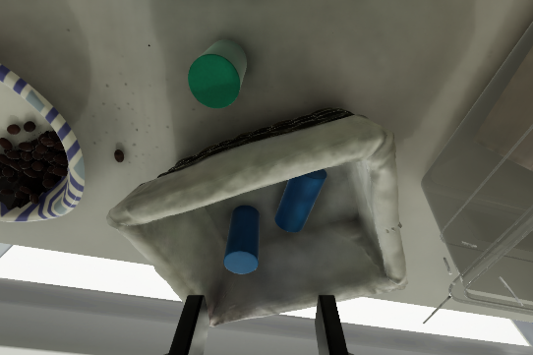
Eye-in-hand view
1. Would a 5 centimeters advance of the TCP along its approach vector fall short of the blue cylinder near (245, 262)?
Yes.
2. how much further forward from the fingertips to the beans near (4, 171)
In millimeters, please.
132 millimeters.
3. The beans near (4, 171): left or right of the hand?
Left.
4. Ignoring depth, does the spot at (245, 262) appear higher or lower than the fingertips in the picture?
Higher.
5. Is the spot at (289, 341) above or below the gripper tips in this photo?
Below.
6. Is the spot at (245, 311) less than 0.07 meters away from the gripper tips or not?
No.
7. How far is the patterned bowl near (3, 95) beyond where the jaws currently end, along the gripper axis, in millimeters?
140 millimeters.
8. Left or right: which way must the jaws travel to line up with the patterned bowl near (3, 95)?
Left.
